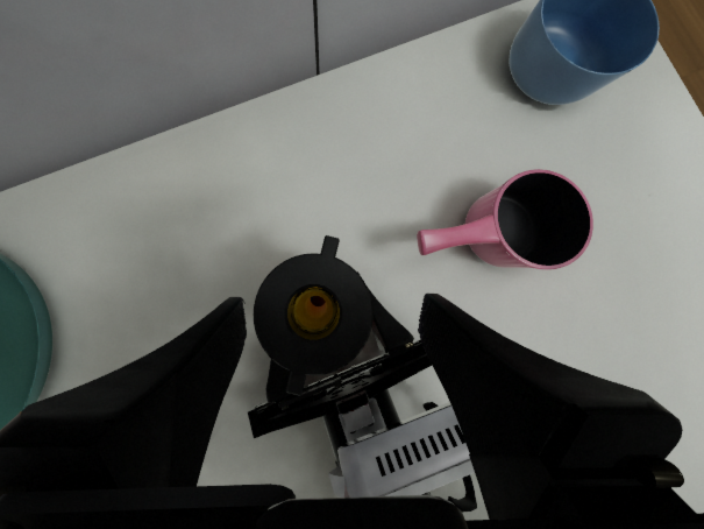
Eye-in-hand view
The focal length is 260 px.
Question: I'm trying to aim at the pink saucepan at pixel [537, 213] — tell me the sideways and up/down shift. In m, please.
Answer: right: 0.22, then up: 0.00

Question: Report fingertip-to-blue bowl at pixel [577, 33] range. In m, please.
Answer: 0.42

Question: Which way should you move, and how far in each direction, so you point directly at the spot at pixel [534, 344]? In m, please.
Answer: right: 0.21, then down: 0.12

Question: Which way to the collar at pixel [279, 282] from the tool tip, left or right?
Answer: left

Question: Looking at the image, is the spot at pixel [541, 246] situated on the gripper's left or right?
Answer: right

